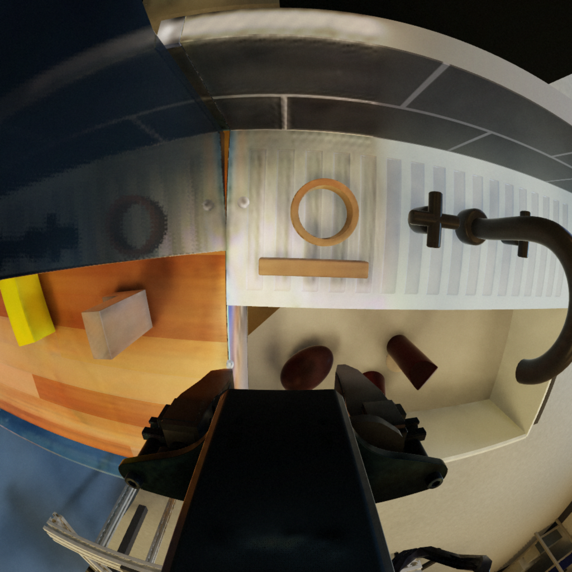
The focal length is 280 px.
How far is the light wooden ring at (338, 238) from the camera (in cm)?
16.2
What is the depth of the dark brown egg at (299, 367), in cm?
27.4
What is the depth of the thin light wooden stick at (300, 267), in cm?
17.1
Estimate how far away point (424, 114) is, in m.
0.113
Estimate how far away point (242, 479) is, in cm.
3.5
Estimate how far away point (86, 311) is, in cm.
12.5
